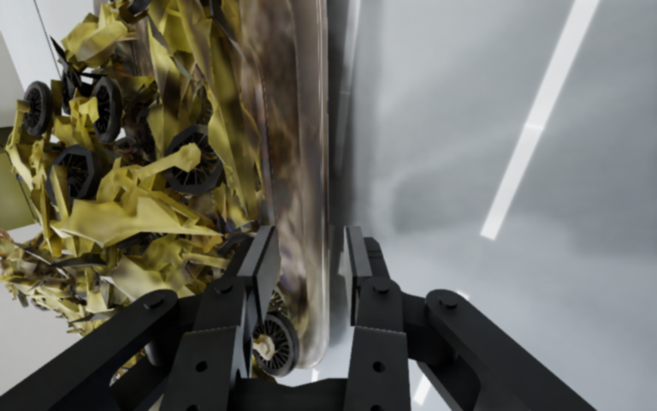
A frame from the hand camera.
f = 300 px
What's the depth to the spot at (x=583, y=144)?
Answer: Approx. 84 mm.
From where this photo was taken, how far away is the spot at (x=20, y=54)?
Answer: Approx. 580 mm.
how far away is the spot at (x=87, y=358) from the camera in this shot
Answer: Approx. 69 mm.
Which one is more distant from the lens: the spot at (x=251, y=296) or the spot at (x=314, y=122)?
Answer: The spot at (x=314, y=122).
If you measured straight from the spot at (x=20, y=54) to the spot at (x=251, y=296) with a ruler, what would you get?
Answer: Approx. 816 mm.
How far does the spot at (x=183, y=357) lie from the point of view of this shot?
Answer: Approx. 63 mm.
If you stretched a string from the spot at (x=183, y=357) straight to the spot at (x=228, y=111), how long would it be?
Answer: Approx. 88 mm.
please estimate depth for the spot at (x=228, y=111)
Answer: Approx. 117 mm.
